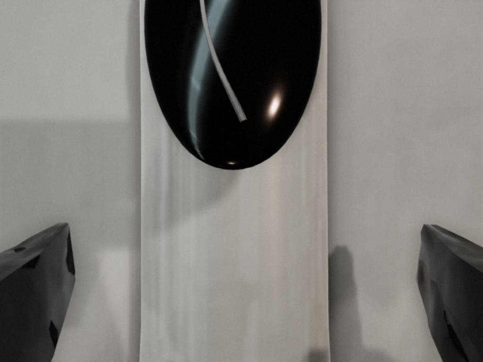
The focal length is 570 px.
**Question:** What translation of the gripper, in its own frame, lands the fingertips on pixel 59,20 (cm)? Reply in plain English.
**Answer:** The TCP reaches pixel 59,20 after a tool-frame translation of 4.6cm left, 3.6cm up and 5.4cm forward.

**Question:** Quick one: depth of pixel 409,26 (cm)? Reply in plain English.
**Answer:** Seen from the camera, pixel 409,26 lies at a depth of 14.4cm.

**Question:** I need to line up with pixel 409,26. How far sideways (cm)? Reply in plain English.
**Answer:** The side-to-side move that centers the gripper on pixel 409,26 is 4.1cm right.

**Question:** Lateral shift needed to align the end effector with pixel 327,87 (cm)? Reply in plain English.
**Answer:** The side-to-side move that centers the gripper on pixel 327,87 is 2.0cm right.

